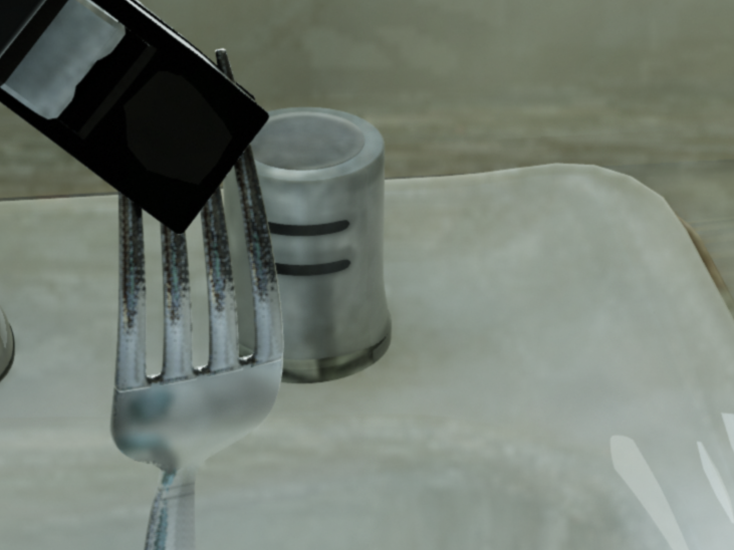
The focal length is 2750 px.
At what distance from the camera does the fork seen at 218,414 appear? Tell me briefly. About 41.8 centimetres.
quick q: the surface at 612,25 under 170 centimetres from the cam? yes
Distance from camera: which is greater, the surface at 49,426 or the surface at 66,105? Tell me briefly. the surface at 49,426
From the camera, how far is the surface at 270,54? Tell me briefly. It's roughly 79.3 centimetres from the lens.
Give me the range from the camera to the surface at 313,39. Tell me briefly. About 79.2 centimetres.
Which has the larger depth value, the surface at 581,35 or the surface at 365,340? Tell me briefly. The surface at 581,35 is more distant.
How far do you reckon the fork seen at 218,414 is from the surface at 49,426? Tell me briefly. They're about 25.6 centimetres apart.
